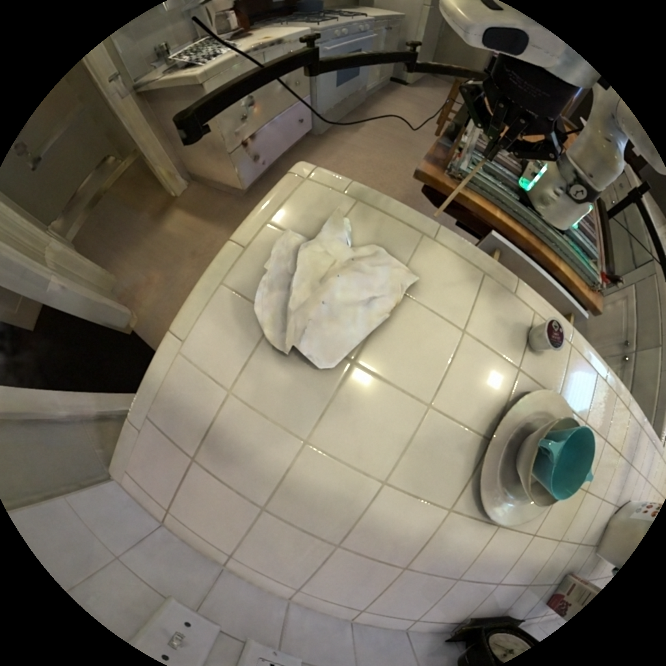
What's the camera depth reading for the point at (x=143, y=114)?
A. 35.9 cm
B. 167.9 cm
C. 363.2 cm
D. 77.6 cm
D.
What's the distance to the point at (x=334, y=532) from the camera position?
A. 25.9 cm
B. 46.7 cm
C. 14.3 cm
A.
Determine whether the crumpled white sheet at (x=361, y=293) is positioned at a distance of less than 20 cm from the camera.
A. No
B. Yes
A.
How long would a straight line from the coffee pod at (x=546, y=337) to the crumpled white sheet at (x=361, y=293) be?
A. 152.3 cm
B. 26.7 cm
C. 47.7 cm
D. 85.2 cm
B.
